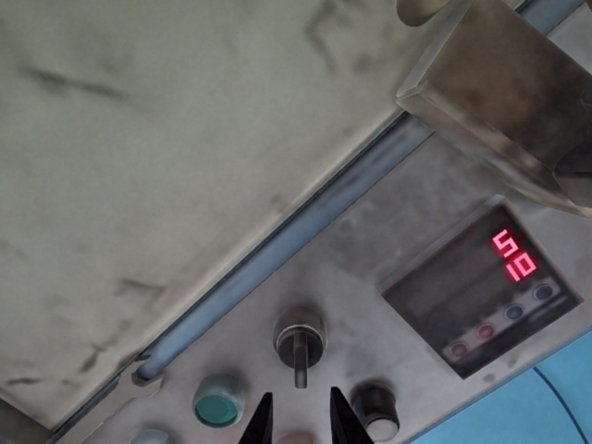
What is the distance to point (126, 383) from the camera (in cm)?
17.0

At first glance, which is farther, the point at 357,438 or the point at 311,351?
the point at 311,351

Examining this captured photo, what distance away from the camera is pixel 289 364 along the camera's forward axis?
0.15 m

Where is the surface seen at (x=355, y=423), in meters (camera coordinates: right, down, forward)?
(0.020, 0.067, 0.095)

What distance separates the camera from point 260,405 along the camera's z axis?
0.11m

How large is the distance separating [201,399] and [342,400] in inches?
3.76

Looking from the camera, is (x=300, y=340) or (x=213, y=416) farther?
(x=213, y=416)

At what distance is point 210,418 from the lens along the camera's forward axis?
6.58 inches

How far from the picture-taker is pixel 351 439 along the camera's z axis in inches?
3.44

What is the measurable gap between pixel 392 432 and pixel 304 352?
0.250 ft

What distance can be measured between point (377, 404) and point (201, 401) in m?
0.10

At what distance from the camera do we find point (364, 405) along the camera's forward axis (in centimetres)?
16.1

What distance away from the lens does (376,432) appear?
6.17 inches

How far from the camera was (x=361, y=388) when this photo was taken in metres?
0.17

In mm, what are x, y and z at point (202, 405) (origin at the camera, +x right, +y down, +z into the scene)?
(-54, 105, 164)

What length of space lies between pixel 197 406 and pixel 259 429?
89 millimetres

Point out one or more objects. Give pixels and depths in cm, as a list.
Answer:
- black selector switch [305, 347]: 13.3 cm
- grey wrench [90, 421]: 17.8 cm
- green button [211, 406]: 16.4 cm

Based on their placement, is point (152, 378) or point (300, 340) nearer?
point (300, 340)
